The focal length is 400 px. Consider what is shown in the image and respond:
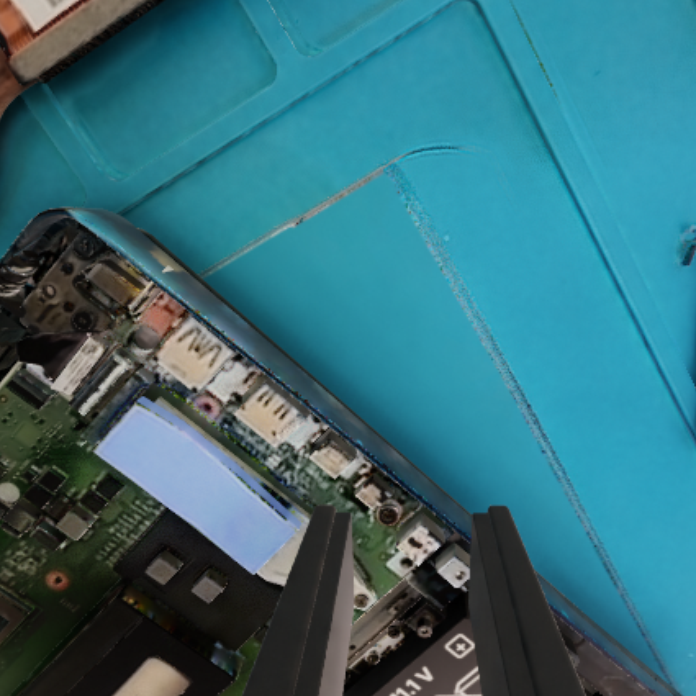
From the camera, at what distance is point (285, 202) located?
10.7 centimetres

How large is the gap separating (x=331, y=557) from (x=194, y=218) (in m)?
0.089

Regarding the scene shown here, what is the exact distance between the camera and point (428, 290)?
0.357ft

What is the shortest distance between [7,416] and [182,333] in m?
0.054

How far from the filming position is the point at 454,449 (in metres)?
0.124

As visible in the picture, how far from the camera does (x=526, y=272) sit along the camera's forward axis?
10.3 centimetres

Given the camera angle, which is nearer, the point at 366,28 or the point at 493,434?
the point at 366,28

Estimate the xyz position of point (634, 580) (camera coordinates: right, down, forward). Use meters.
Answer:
(0.093, 0.073, 0.130)

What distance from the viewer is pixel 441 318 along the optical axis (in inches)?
4.36

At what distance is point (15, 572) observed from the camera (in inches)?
5.46

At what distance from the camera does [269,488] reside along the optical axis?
0.116m

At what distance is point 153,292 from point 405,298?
6.3 centimetres

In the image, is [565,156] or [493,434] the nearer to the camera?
[565,156]

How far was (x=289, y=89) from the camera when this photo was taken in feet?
0.312

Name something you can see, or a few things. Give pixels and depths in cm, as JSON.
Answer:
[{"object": "laptop heatsink", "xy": [66, 4], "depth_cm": 9.0}]

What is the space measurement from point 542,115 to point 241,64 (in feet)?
0.255

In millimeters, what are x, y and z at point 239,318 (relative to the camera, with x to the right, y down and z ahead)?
(-27, -9, 111)

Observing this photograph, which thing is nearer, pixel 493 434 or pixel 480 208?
pixel 480 208
